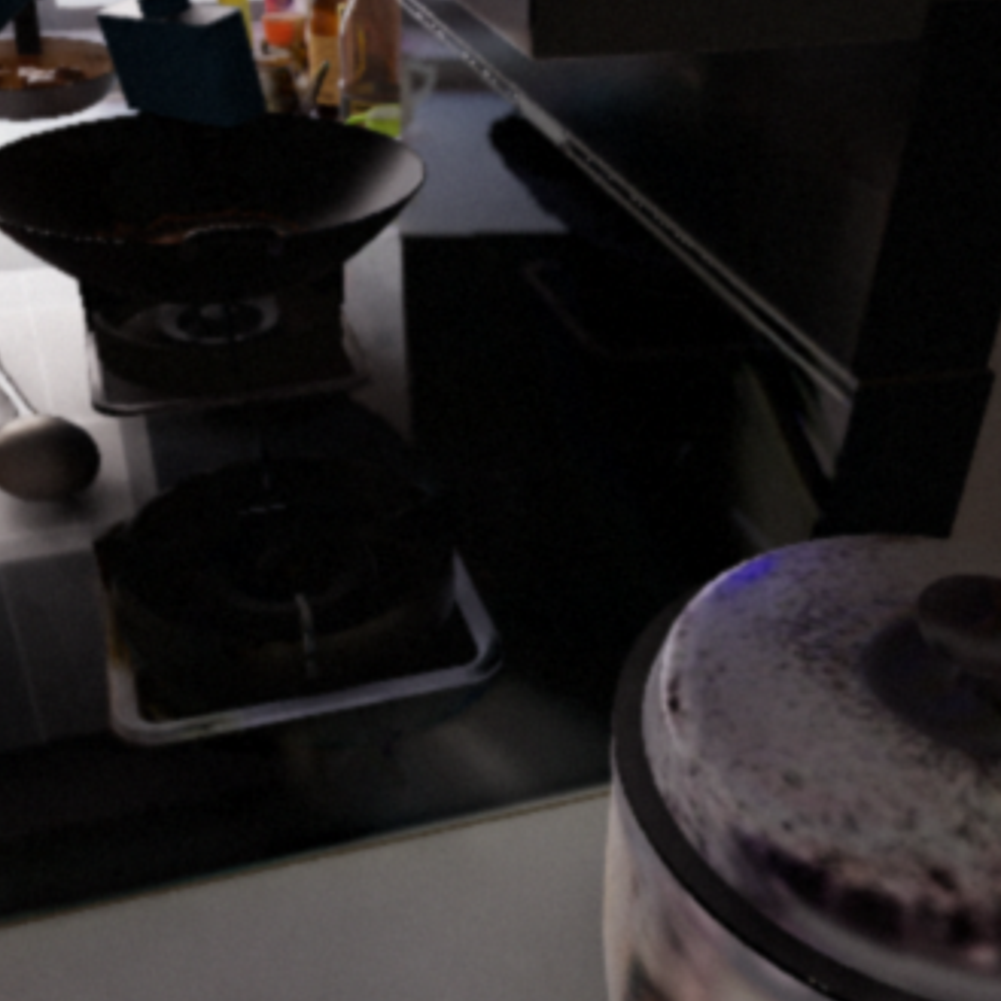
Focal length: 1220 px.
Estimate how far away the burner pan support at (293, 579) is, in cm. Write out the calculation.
Physical size ~ 23.8 cm
Edge pixels: (125, 524), (440, 628)
Size in the image = sqrt((440 - 125)**2 + (628 - 524)**2) = 332 px
Distance = focal length * physical size / size in the image = 1220 * 23.8 / 332 = 87.5 cm
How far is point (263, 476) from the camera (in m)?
0.928
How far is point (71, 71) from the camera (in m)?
1.201
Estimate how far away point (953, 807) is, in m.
0.389
